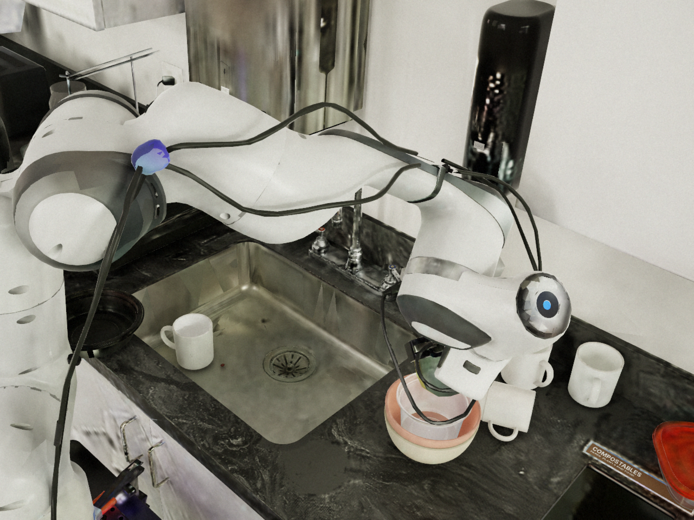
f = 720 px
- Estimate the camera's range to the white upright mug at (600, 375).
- 4.0 ft
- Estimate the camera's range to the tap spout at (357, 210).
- 4.8 ft
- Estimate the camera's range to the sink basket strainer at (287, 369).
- 5.1 ft
